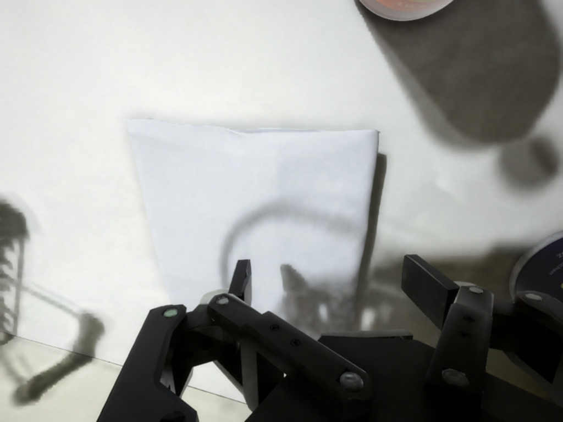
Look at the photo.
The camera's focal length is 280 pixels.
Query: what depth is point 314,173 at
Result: I'd estimate 167 mm.
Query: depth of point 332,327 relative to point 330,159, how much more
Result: 58 mm behind.
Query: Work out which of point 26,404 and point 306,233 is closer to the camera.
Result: Point 306,233 is in front.
